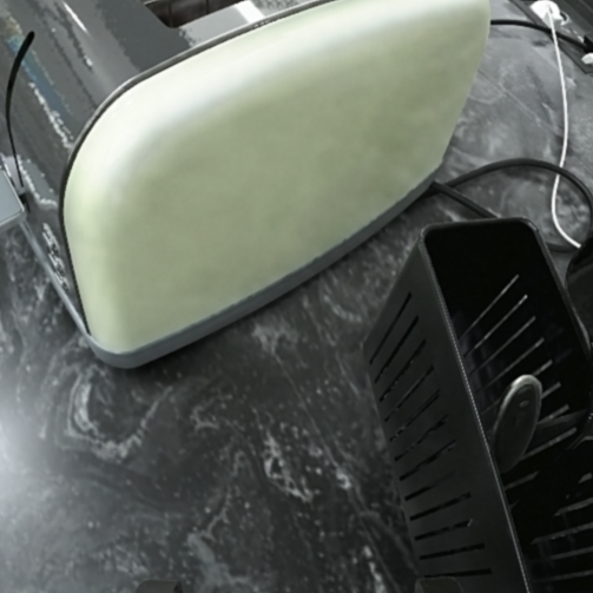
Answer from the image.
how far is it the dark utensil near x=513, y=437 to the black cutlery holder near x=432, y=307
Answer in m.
Roughly 0.062m

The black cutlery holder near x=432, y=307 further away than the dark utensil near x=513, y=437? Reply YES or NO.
YES

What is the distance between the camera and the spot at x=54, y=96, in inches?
Roughly 7.0in

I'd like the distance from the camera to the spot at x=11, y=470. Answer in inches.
Roughly 10.4in

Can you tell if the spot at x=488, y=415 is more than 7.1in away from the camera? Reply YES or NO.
YES

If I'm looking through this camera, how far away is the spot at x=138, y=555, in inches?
Roughly 10.1in

